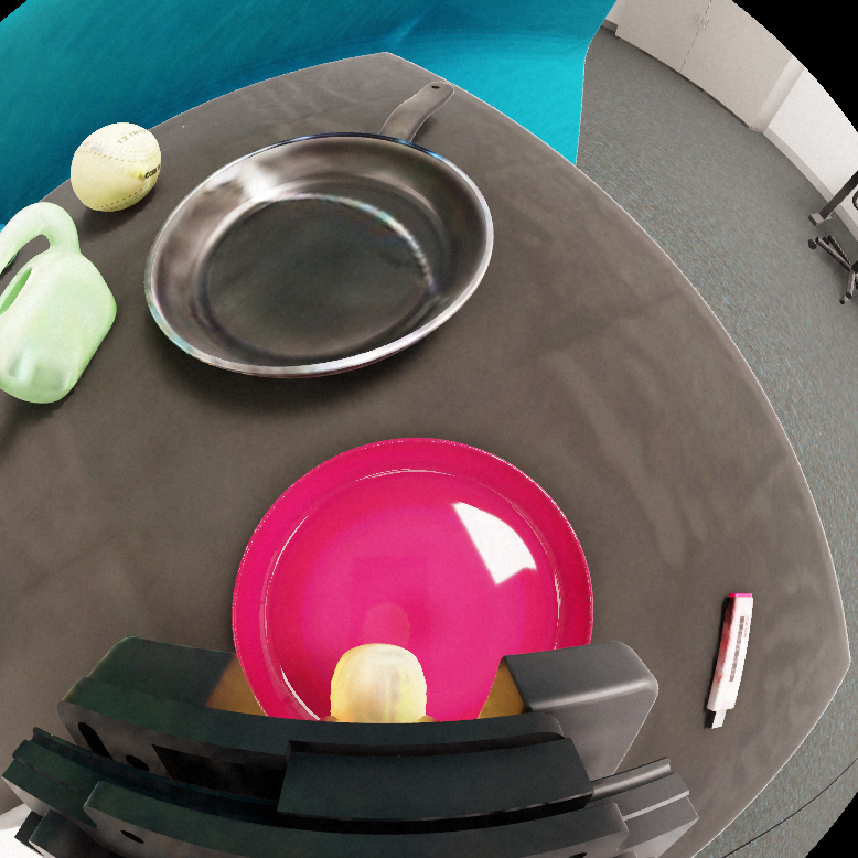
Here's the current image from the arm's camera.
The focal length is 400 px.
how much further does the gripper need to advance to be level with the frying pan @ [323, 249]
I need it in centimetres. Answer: 18.0 cm
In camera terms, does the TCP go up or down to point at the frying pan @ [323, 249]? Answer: up
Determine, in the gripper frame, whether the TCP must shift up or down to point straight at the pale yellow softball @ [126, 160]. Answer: up
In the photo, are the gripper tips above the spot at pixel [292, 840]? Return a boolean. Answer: true
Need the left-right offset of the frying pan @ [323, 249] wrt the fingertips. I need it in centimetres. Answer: left: 4.2 cm
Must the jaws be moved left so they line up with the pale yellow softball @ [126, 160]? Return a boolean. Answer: true
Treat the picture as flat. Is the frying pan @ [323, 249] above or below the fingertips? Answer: above
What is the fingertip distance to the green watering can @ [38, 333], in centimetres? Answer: 29.8 cm
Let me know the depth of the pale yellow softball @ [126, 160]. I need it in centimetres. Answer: 23.2 cm
